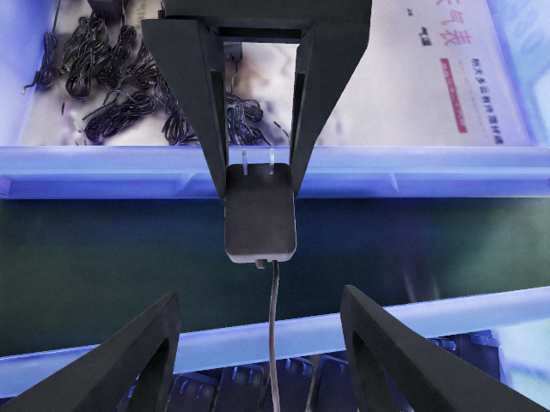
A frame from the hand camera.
I want the depth gap: how far behind point (x=310, y=406) is the hank seen at (x=125, y=111), in mm? Return JSON.
Answer: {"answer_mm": 86}
camera to the adapter seen at (x=250, y=195) longer than camera to point (x=22, y=322)? Return JSON.
Answer: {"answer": false}
Can you estimate how far the hank seen at (x=125, y=111) is from the adapter seen at (x=250, y=195), in mm? Return JSON.
Answer: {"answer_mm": 270}
Point (x=441, y=160) and point (x=231, y=319): which of them is farther from the lens? Return JSON.
Answer: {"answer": "point (x=231, y=319)"}
What's the depth of point (x=467, y=228) in this frame, in mm? Return JSON.
Answer: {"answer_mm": 329}
Please determine whether point (x=160, y=261) is closer to the camera than point (x=479, y=154). Return JSON.
Answer: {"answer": false}
Determine the distance from point (x=160, y=261) to point (x=310, y=406). (Unit: mm) Return JSON.
Answer: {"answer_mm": 189}
